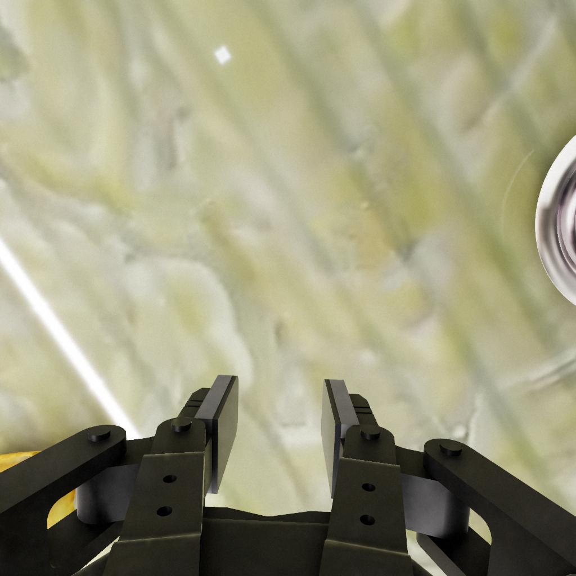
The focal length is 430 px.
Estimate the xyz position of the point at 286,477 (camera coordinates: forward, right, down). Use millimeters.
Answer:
(255, -1, 111)

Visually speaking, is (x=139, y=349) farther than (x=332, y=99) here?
Yes

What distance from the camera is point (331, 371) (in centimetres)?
24.3

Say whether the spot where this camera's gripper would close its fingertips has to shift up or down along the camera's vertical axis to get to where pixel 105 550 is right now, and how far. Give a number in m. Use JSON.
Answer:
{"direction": "down", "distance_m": 0.122}

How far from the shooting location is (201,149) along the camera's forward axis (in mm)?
228

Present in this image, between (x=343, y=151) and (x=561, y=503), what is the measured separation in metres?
0.232

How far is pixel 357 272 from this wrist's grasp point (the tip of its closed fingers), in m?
0.106

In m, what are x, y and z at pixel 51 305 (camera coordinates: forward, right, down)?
(0.247, -0.135, 0.010)

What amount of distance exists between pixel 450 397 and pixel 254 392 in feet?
0.358

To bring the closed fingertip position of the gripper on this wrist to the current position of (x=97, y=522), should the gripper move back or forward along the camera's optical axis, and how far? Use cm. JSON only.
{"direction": "back", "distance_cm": 4.7}

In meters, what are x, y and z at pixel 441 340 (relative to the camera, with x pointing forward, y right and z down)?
(0.236, 0.083, 0.029)

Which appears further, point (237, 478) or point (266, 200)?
point (237, 478)

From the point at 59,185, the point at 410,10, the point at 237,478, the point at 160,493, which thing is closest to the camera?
the point at 160,493

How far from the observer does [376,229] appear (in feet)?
0.750

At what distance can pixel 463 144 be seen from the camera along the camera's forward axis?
219mm

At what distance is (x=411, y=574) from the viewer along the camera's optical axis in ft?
0.186

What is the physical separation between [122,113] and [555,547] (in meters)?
0.244

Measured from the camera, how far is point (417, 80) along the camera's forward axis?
0.707 feet

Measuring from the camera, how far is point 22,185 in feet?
0.777

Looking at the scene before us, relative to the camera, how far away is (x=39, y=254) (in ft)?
0.796

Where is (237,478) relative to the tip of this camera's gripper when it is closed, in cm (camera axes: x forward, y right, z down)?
(10.8, -2.7, 7.1)

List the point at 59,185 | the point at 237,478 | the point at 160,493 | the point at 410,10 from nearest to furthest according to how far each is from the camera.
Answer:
the point at 160,493 → the point at 410,10 → the point at 59,185 → the point at 237,478

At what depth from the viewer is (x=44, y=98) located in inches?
9.00

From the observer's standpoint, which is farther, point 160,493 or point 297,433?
point 297,433

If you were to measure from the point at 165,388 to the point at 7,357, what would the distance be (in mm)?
95

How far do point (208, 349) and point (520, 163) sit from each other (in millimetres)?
191

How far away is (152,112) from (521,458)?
0.276 m
